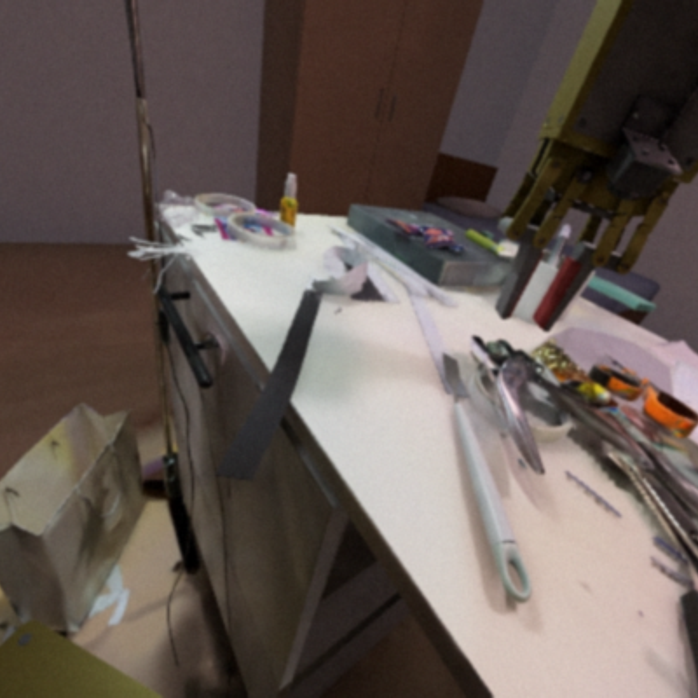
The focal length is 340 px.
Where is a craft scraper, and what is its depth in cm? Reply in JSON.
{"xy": [482, 484], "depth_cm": 20.5}
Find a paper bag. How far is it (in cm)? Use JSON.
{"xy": [75, 496], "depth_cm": 57.2}
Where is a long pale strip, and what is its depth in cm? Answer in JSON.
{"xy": [437, 342], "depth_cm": 35.6}
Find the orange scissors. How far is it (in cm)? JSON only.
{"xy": [655, 407], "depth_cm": 25.6}
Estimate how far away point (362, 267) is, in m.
0.40
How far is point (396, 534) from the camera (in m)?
0.18
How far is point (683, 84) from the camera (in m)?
0.19
